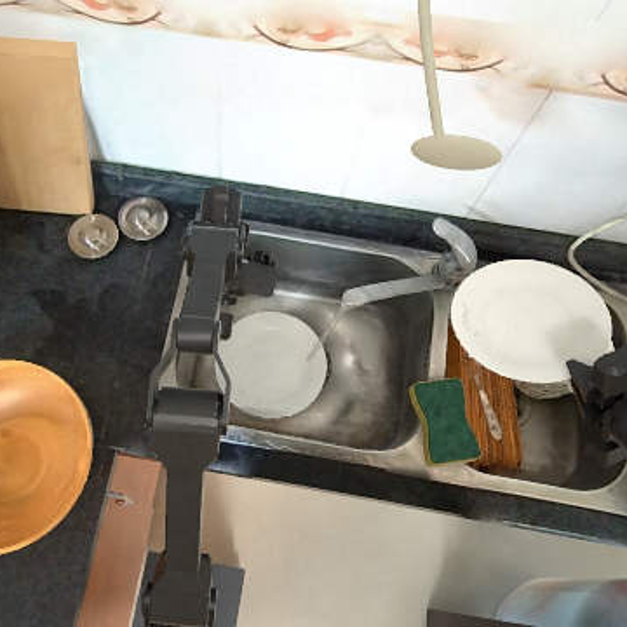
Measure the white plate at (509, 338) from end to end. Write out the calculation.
True size ≈ 20.0 cm
Edge pixels: (451, 321), (610, 321)
Apparent size = 610 − 451 = 159 px
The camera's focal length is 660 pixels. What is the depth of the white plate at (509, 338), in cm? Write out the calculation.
Depth = focal length × true size ÷ apparent size = 660 × 20.0 ÷ 159 = 83.0 cm
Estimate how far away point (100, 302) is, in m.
1.074
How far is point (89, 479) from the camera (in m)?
0.970
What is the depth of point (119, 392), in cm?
101.9
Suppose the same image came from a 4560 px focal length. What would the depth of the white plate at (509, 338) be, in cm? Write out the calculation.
Depth = focal length × true size ÷ apparent size = 4560 × 20.0 ÷ 159 = 573.6 cm
